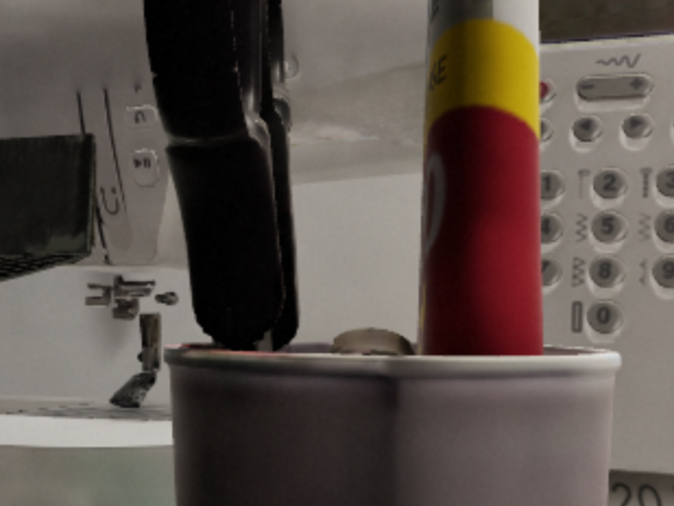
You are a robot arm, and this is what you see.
Q1. Tell me the distance between pixel column 339, row 107 and pixel column 22, row 103.
(A) 11.6 in
(B) 44.3 in
(C) 22.7 in
(D) 5.9 in
A1. (D)

Q2. From the camera's point of view, is pixel column 291, row 73 or pixel column 513, row 64 farther away?
(A) pixel column 291, row 73
(B) pixel column 513, row 64
A2. (A)

Q3. From pixel column 358, row 158, how far is pixel column 291, row 73?
(A) 4.3 in
(B) 2.4 in
A3. (B)

